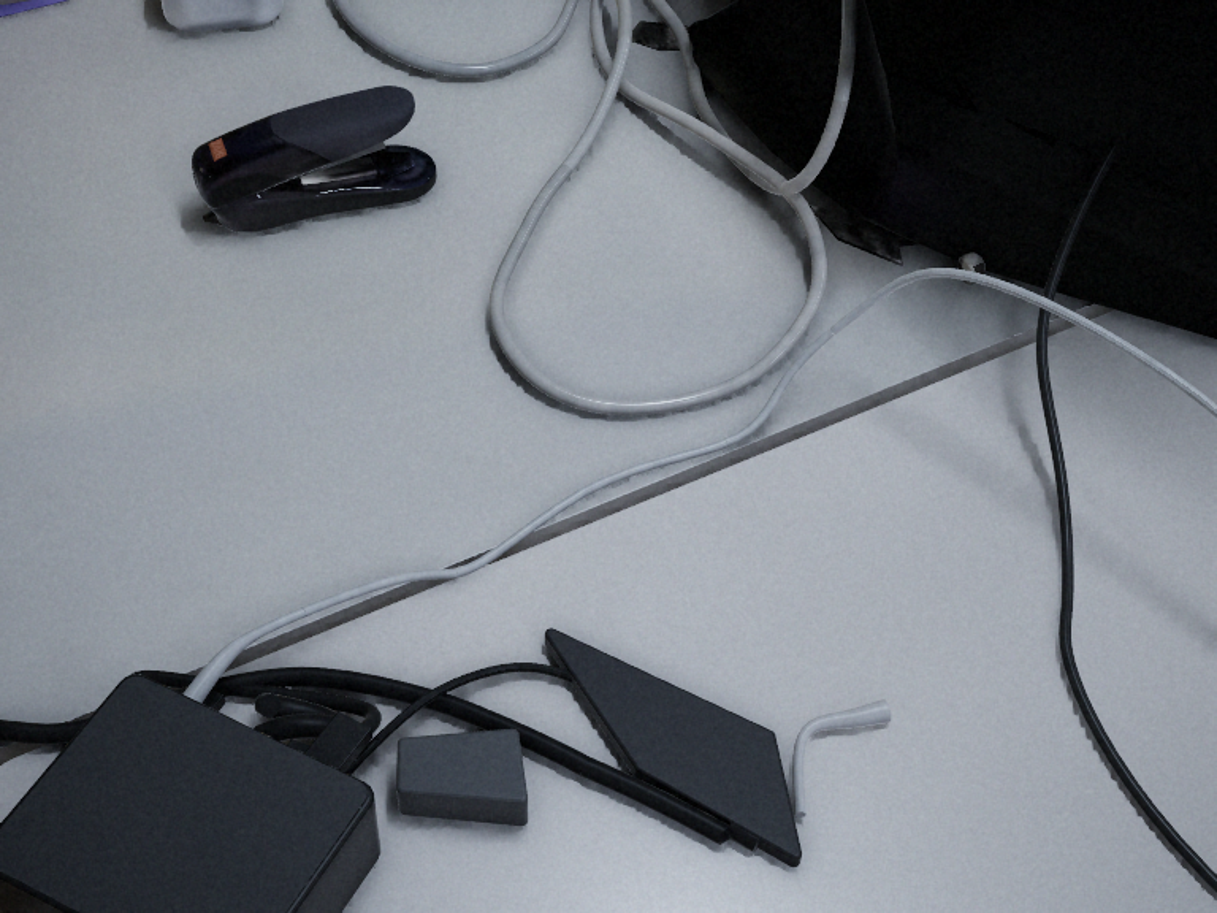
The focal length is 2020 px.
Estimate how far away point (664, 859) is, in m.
0.877
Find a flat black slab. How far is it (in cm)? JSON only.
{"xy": [696, 744], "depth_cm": 90.3}
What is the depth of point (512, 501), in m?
1.003
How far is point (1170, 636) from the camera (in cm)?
96.0
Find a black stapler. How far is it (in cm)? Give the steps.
Location: (306, 173)
Opposite edges: (299, 106), (324, 215)
Apparent span = √((324 − 299)² + (215 − 106)²) = 112 px
Actual span ≈ 6.2 cm
Distance = focal length × actual span / apparent span = 2020 × 6.2 / 112 = 111.8 cm
